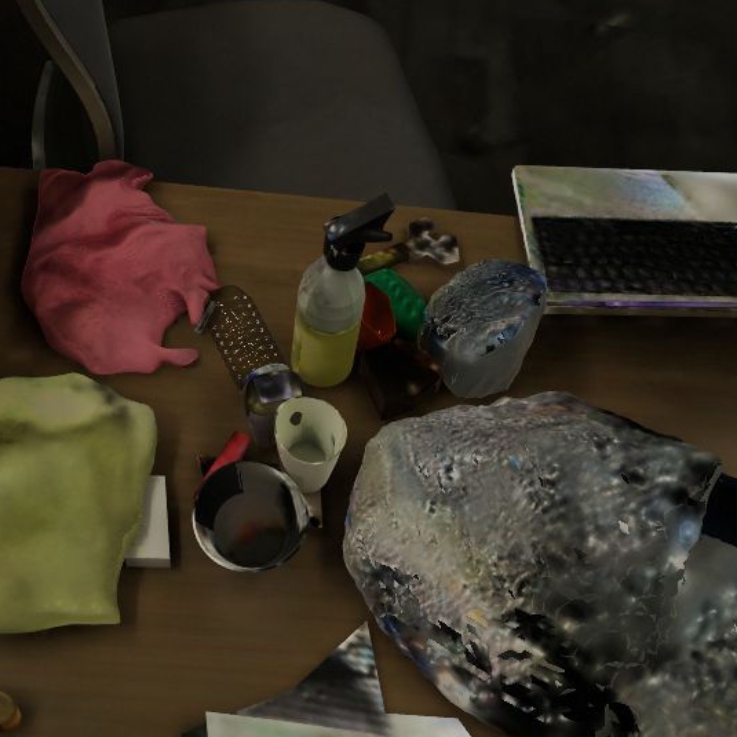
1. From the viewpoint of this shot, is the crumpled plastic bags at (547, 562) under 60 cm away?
no
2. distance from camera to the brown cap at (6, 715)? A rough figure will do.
around 94 cm
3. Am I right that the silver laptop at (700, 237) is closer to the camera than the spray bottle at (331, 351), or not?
no
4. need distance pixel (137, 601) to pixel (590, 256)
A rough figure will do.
around 64 cm
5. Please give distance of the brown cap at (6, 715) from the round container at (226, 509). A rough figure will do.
around 26 cm
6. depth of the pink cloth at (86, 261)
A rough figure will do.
around 119 cm
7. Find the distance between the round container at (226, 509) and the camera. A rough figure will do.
around 108 cm
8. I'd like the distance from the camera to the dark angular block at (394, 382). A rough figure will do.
around 116 cm
